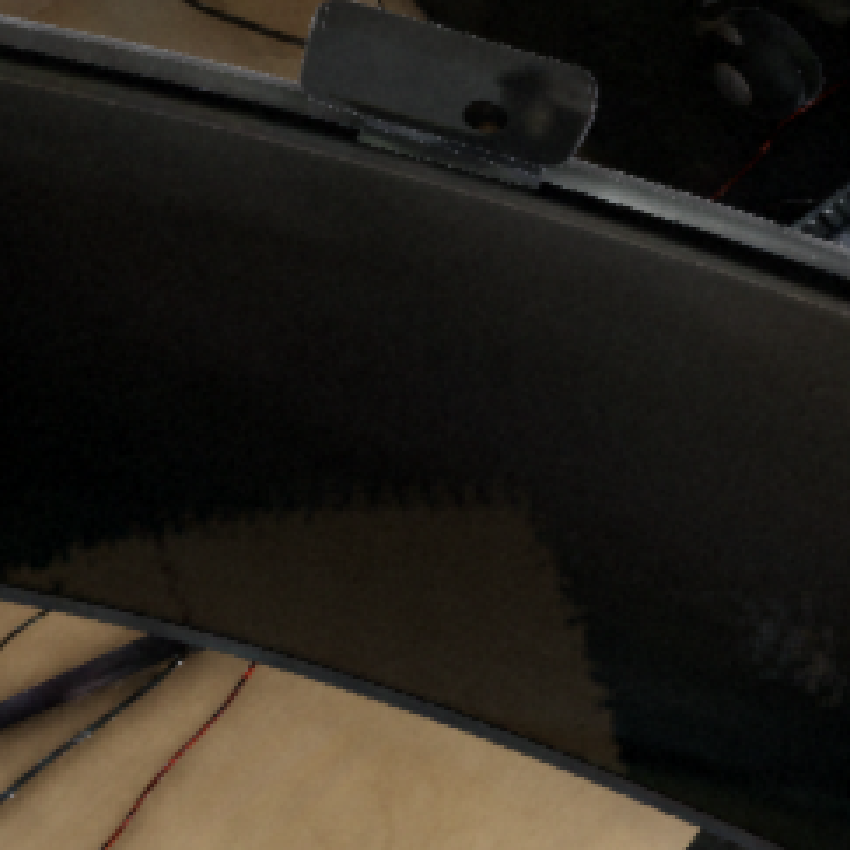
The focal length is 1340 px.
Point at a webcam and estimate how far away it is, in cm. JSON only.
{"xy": [494, 120], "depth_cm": 40.8}
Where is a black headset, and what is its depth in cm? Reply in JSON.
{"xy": [753, 82], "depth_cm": 111.1}
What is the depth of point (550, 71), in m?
0.40
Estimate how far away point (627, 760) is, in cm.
73.1
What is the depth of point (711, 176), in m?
1.15
